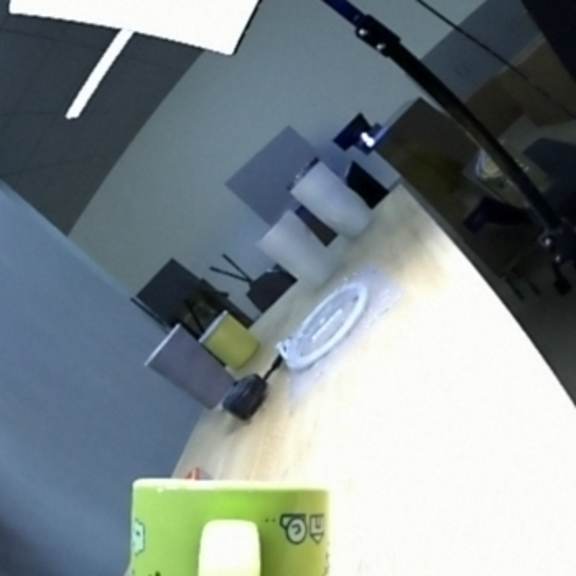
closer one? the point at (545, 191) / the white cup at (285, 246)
white cup at (285, 246)
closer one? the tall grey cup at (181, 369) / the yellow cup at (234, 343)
tall grey cup
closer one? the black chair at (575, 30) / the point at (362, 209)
point at (362, 209)
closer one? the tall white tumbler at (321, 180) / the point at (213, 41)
point at (213, 41)
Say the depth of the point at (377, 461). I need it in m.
0.285
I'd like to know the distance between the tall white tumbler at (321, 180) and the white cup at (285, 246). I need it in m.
0.162
